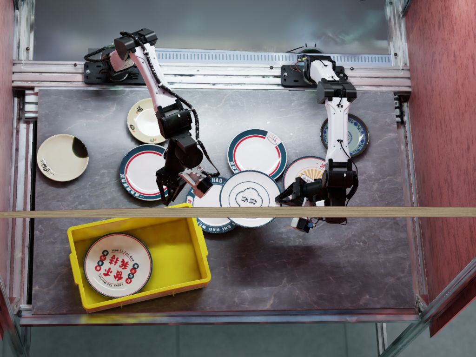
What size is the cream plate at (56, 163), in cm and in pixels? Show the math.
Physical span ~ 15.1 cm
Edge pixels: (45, 175), (80, 140)
Span in the image = sqrt((80 - 45)**2 + (175 - 140)**2) = 49 px
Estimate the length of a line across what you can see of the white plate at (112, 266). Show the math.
Physical span ~ 19.6 cm
Edge pixels: (84, 273), (151, 256)
Span in the image = sqrt((151 - 84)**2 + (273 - 256)**2) = 69 px
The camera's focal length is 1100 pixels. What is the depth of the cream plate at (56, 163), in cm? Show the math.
Distance from the camera = focal length * physical span / span in the image = 1100 * 15.1 / 49 = 339.0 cm
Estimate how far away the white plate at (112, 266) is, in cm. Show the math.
Distance from the camera = focal length * physical span / span in the image = 1100 * 19.6 / 69 = 312.5 cm
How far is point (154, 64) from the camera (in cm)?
292.1
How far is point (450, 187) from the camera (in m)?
3.03
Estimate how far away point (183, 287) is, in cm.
304.4
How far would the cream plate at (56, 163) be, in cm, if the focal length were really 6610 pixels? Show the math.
Distance from the camera = focal length * physical span / span in the image = 6610 * 15.1 / 49 = 2037.0 cm
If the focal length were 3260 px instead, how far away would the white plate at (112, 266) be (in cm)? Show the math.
Distance from the camera = focal length * physical span / span in the image = 3260 * 19.6 / 69 = 926.0 cm
